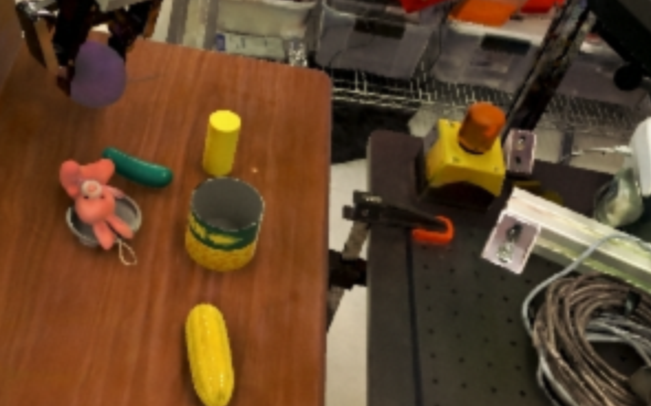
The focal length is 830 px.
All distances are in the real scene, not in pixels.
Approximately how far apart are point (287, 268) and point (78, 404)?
22.6 centimetres

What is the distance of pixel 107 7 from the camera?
23.95 inches

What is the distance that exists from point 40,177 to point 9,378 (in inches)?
8.55

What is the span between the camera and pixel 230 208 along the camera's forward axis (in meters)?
0.77

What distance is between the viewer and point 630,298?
757mm

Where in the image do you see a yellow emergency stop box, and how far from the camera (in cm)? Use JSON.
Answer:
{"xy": [468, 153], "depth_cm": 84.7}

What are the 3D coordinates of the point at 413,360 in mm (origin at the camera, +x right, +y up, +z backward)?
(76, -137, -721)

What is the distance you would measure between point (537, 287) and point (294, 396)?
263mm

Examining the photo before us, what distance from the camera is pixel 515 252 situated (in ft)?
2.69

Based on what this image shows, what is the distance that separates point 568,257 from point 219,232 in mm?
347

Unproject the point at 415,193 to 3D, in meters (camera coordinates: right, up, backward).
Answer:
(0.094, 0.010, -0.875)

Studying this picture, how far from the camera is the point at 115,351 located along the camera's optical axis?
0.66m

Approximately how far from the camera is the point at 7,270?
688mm

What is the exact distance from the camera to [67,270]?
27.59 inches

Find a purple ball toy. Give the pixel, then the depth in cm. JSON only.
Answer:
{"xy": [93, 60], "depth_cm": 75.8}

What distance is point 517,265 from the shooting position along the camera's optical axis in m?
0.81

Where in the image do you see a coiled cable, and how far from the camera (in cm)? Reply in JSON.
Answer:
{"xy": [607, 398], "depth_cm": 67.8}
